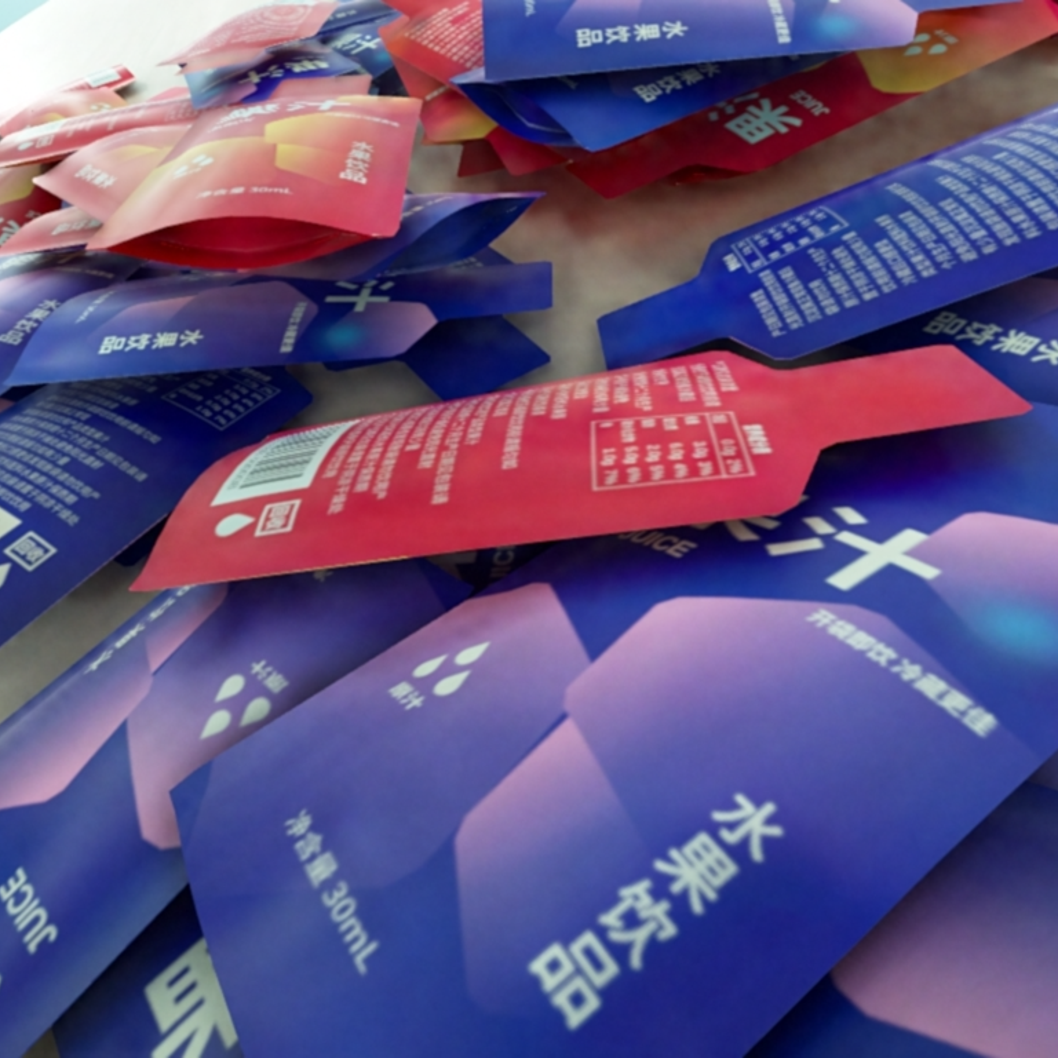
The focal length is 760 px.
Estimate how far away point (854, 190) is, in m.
0.18
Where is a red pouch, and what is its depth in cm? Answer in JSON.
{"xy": [562, 462], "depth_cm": 11.6}
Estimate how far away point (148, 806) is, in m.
0.10
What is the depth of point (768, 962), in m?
0.06
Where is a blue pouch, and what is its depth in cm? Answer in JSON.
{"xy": [858, 274], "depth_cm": 15.6}
